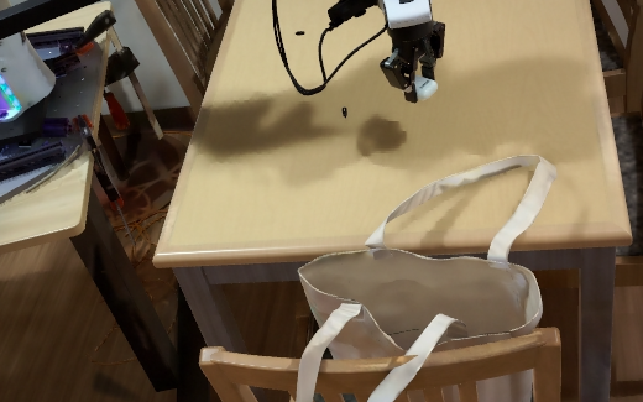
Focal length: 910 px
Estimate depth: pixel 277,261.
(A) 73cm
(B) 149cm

B

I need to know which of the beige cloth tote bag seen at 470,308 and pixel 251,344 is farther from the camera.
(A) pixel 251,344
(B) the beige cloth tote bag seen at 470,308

A

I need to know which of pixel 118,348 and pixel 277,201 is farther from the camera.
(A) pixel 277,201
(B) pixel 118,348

B

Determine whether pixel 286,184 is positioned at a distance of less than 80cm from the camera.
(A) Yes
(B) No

B

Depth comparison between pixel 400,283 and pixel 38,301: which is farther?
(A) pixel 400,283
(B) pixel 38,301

B

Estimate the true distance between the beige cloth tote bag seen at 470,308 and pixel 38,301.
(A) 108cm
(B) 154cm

B

